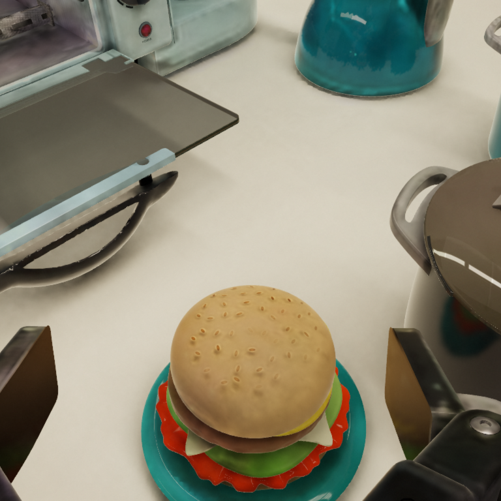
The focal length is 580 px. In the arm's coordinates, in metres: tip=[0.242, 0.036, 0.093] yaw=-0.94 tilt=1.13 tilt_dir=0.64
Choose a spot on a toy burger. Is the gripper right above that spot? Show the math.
Toy burger: pixel (255, 352)
Spot straight below the gripper: (236, 468)
Offset right in the image ≈ 0.008 m
Offset up in the image ≈ 0.025 m
Image right, in the arm's axes = (cos(yaw), sin(yaw)) = (cos(-0.94), sin(-0.94)) = (0.590, -0.808)
Image up, in the arm's axes = (-sin(yaw), cos(yaw)) = (0.808, 0.590)
Move = offset right × image right + offset up × image up = 0.008 × (0.590, -0.808) + 0.025 × (0.808, 0.590) = (0.025, 0.008) m
Goal = tip + move = (0.242, 0.036) + (0.025, 0.008) = (0.267, 0.044) m
Distance to move = √(0.025² + 0.008²) = 0.026 m
Lined up (within 0.02 m)? 0.026 ≥ 0.02, so no
